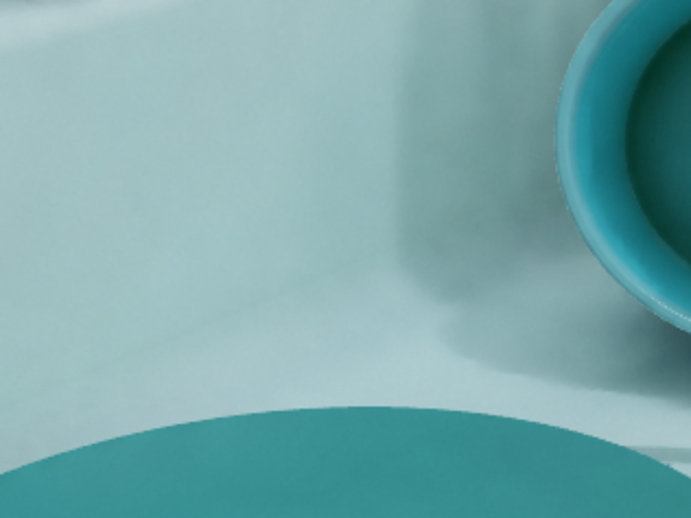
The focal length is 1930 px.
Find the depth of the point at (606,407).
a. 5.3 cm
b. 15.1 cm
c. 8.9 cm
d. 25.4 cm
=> d.
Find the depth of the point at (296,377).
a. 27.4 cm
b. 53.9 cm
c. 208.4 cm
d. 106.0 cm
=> a.
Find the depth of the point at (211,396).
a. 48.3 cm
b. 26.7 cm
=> b.
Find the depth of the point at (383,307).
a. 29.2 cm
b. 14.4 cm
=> a.
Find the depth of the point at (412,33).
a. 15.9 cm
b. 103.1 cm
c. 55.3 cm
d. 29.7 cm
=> d.
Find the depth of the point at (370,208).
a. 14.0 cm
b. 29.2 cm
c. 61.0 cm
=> b.
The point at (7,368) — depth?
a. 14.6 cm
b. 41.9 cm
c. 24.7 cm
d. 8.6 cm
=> c.
